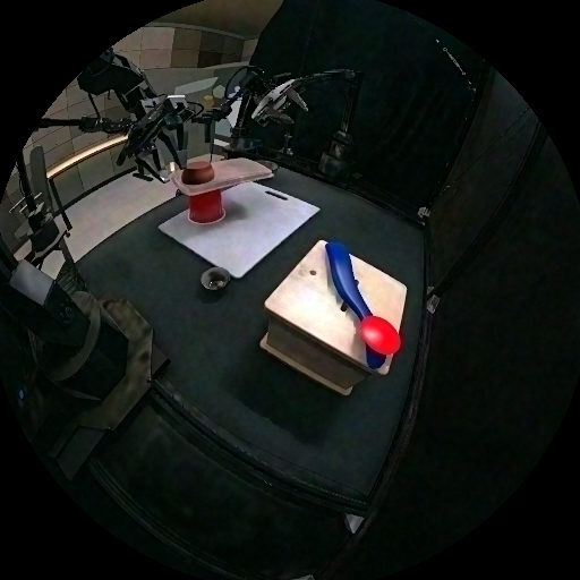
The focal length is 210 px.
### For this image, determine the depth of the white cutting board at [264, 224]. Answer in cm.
Around 47.5 cm

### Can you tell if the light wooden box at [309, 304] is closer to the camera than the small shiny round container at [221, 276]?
Yes

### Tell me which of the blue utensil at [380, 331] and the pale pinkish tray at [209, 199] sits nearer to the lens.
The blue utensil

